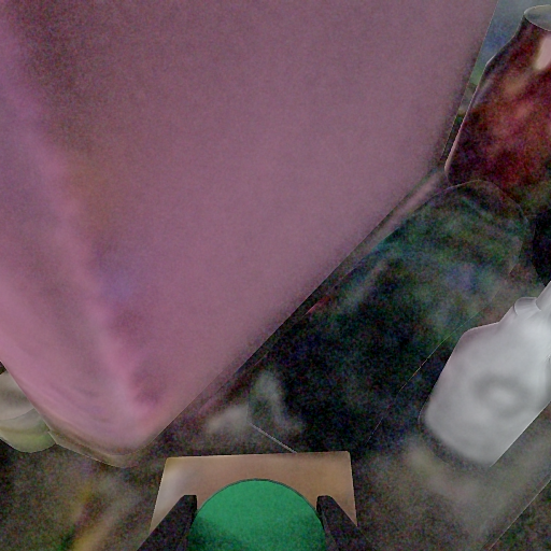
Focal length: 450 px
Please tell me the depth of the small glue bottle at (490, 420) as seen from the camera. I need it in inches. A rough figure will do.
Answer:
6 inches
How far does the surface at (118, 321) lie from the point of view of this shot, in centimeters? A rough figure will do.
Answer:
11 centimeters
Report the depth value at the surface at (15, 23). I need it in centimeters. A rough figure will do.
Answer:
6 centimeters
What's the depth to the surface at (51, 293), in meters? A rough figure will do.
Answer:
0.09 meters
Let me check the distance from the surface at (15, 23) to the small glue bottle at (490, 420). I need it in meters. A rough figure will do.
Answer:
0.16 meters
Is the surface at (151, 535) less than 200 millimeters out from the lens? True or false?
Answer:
True
